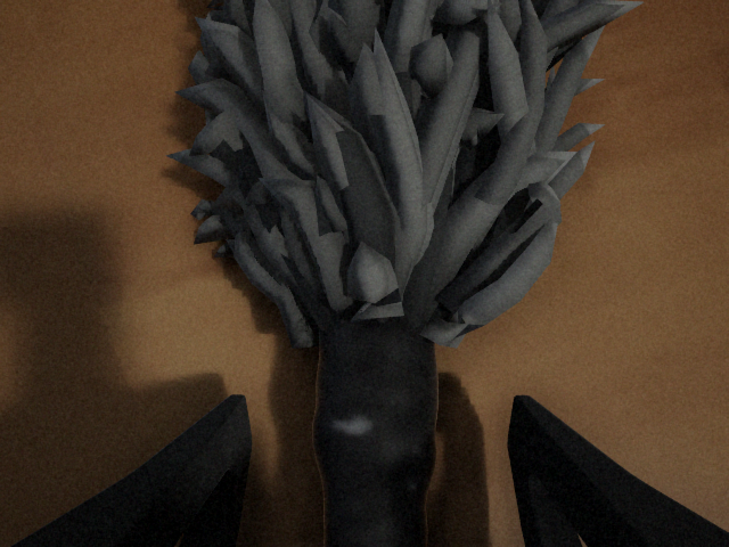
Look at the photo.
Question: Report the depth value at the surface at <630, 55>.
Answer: 16.5 centimetres

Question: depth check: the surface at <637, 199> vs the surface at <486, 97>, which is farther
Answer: the surface at <637, 199>

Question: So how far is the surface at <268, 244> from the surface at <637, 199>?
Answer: 10.6 centimetres

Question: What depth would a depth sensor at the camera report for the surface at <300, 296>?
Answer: 10.4 centimetres

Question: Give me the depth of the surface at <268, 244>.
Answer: 10.3 centimetres

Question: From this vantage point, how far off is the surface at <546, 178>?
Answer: 10.0 centimetres

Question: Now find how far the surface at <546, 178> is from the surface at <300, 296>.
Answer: 5.4 centimetres

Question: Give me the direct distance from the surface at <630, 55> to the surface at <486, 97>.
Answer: 9.6 centimetres

